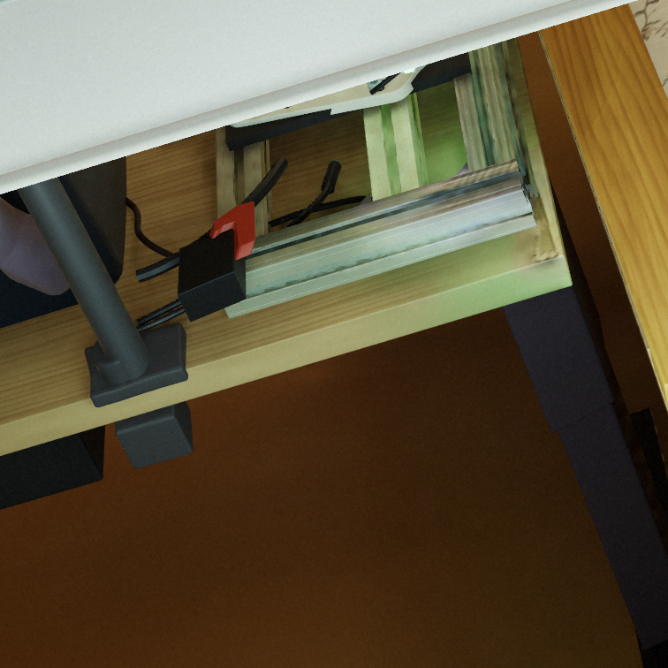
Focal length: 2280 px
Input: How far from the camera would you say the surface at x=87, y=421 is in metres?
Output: 1.74 m.
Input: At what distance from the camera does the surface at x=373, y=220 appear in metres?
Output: 1.73 m.
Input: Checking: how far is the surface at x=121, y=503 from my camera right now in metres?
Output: 2.83 m.
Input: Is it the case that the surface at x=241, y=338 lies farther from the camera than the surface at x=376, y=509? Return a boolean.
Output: False
